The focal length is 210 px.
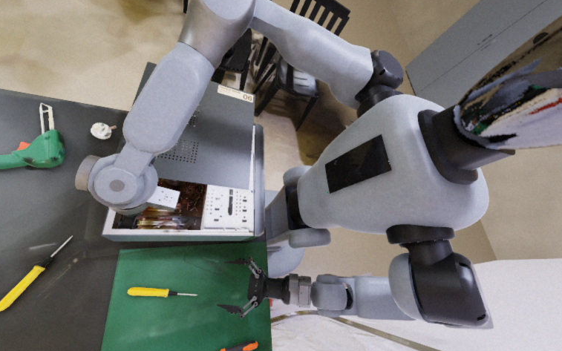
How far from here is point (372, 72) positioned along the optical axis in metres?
0.436

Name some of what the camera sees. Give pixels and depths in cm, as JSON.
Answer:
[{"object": "yellow screwdriver", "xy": [8, 298], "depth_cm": 45.4}]

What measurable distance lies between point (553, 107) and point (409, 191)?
167 millimetres

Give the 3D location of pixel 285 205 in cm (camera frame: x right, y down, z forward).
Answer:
(1.5, 10.8, 74.1)

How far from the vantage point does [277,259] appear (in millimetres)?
1265

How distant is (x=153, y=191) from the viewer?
36.8cm

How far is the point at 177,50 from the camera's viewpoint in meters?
0.331

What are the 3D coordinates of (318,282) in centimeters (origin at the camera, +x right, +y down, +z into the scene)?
(9.9, 28.1, 54.7)

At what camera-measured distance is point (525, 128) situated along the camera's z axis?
229mm

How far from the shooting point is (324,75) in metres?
0.444

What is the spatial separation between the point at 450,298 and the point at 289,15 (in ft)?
1.759

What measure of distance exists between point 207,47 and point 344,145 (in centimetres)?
31.2

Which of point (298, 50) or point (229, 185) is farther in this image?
point (229, 185)

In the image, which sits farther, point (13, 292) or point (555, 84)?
point (13, 292)

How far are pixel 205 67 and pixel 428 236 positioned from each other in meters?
0.455

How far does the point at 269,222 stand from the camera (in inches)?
40.58

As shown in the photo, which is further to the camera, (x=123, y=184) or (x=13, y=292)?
(x=13, y=292)

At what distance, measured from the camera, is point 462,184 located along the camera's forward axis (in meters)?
0.334
